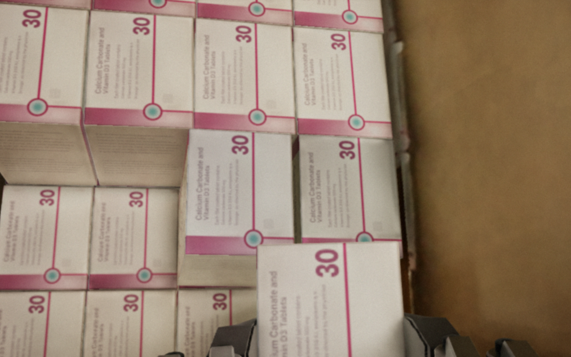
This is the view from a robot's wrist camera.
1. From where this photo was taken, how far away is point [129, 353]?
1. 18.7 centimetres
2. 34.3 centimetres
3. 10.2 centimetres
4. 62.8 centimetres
2. 34.3 centimetres
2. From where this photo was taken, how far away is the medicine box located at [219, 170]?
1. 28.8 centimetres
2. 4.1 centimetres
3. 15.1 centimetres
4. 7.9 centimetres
1. 28.8 centimetres
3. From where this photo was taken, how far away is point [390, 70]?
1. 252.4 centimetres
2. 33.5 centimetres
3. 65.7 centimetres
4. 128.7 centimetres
2. 33.5 centimetres
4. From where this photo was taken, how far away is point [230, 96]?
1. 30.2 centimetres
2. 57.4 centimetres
1. 30.2 centimetres
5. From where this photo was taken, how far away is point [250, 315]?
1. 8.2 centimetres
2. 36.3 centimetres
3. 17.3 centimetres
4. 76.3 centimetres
2. 36.3 centimetres
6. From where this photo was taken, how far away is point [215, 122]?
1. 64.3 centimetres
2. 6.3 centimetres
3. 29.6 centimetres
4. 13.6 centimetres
3. 29.6 centimetres
